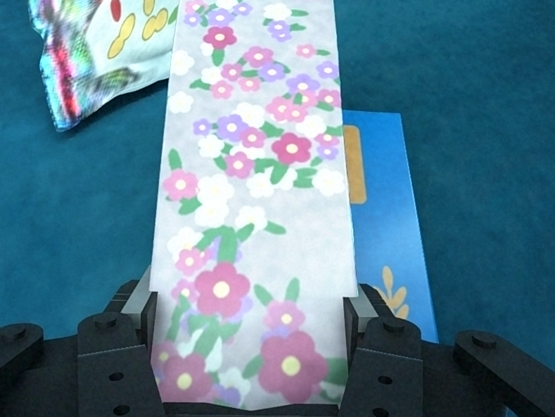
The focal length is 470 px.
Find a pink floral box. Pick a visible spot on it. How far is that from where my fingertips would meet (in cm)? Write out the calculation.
Where the fingertips would meet: pixel (249, 300), depth ≈ 15.0 cm
Pink floral box: pixel (262, 136), depth ≈ 15.0 cm
Forward = object depth - fingertip depth = 15.0 - 15.0 = 0.0 cm
Right of the fingertips ≈ 0.4 cm
Down from the fingertips ≈ -5.2 cm
Total distance = sqrt(forward^2 + right^2 + down^2) = sqrt(0.0^2 + 0.4^2 + (-5.2)^2) = 5.2 cm
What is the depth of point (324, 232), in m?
0.135
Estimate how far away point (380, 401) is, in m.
0.074
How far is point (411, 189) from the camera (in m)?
0.245
